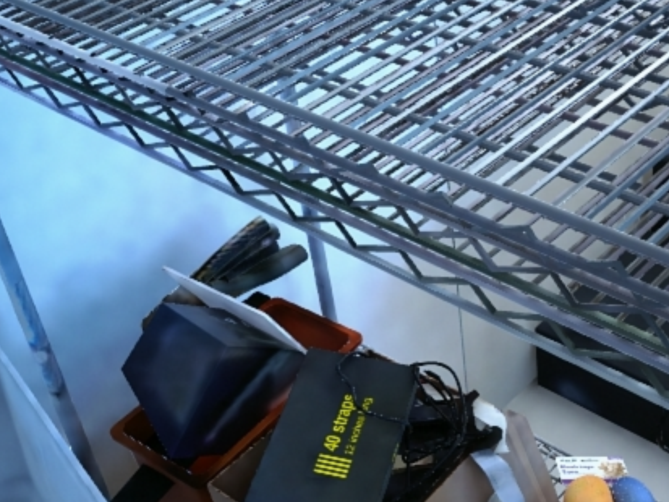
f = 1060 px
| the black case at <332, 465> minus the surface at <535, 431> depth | -1286 millimeters |
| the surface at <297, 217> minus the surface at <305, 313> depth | -862 millimeters |
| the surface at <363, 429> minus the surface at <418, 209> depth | 689 millimeters |
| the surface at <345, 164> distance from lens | 682 millimeters |
